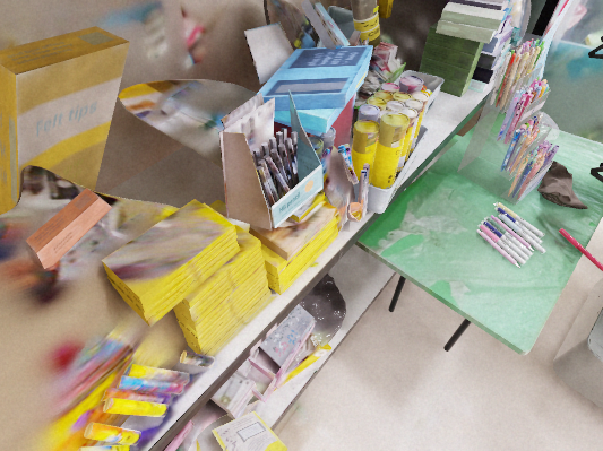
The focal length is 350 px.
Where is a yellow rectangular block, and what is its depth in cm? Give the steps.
Position in the image: (181, 268)
Endpoints: (122, 297), (218, 214)
Span in pixels = √((218 - 122)² + (297 - 214)²) = 127 px
True span ≈ 15.7 cm
Distance from the camera = focal length · true span / span in pixels = 350 · 15.7 / 127 = 43.3 cm
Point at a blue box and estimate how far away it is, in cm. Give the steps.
Position in the image: (339, 66)
Endpoints: (251, 57), (372, 52)
Span in pixels = √((372 - 251)² + (57 - 52)²) = 121 px
True span ≈ 23.9 cm
Distance from the camera = focal length · true span / span in pixels = 350 · 23.9 / 121 = 69.1 cm
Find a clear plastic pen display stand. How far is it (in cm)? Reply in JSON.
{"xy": [488, 157], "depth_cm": 98.5}
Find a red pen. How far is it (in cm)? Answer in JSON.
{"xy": [596, 262], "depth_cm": 85.3}
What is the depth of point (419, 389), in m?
1.152
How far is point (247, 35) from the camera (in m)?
0.640
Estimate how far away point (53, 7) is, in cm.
60.8
